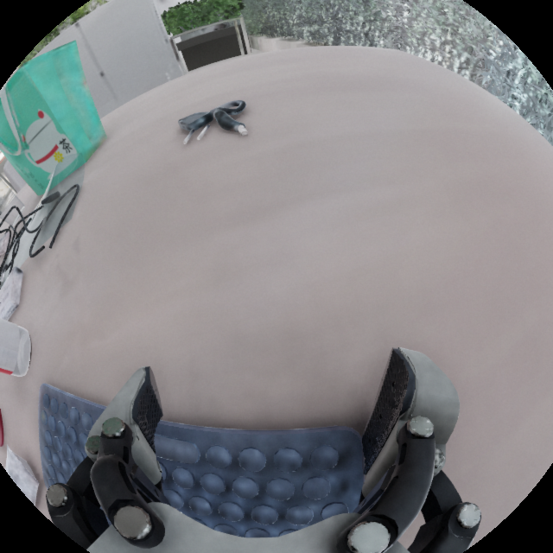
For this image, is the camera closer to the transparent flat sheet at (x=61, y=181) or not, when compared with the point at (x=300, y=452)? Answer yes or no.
no

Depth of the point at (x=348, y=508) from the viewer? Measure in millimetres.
roughly 67 millimetres

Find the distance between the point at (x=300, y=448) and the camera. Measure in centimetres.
roughly 8.8 centimetres

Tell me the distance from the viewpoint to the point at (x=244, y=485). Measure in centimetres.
roughly 8.0 centimetres

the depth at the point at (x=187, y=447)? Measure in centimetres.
roughly 9.1 centimetres

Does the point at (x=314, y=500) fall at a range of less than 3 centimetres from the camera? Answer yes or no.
no

